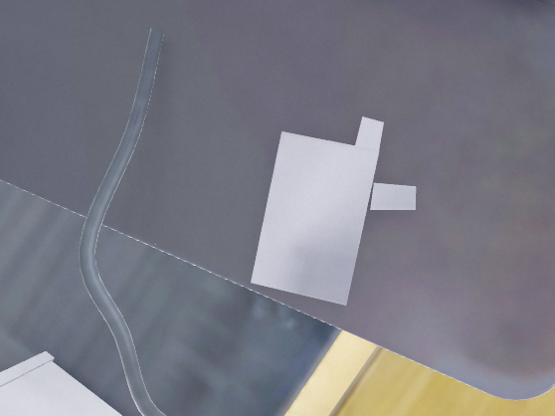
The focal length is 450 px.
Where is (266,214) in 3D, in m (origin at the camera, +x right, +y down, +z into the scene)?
(-0.004, 0.002, 0.160)

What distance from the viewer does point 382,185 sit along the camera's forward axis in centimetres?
15.7

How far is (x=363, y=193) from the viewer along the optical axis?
0.518 feet

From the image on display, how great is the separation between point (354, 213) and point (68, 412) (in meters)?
0.846

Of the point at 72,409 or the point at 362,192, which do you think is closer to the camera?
the point at 362,192

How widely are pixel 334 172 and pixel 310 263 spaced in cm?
3.3

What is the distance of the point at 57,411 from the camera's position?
0.794 meters

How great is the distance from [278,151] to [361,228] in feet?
0.132

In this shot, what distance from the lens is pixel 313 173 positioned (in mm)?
160

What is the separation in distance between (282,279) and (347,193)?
38 millimetres

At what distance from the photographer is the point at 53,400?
81.2 cm

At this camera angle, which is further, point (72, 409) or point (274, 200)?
point (72, 409)

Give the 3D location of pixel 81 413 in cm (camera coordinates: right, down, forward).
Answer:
(-35.7, 37.5, 82.7)

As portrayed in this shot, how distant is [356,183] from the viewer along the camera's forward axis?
15.8 cm

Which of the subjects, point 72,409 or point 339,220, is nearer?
point 339,220

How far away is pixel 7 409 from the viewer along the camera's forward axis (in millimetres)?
730

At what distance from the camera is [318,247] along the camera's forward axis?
0.519ft
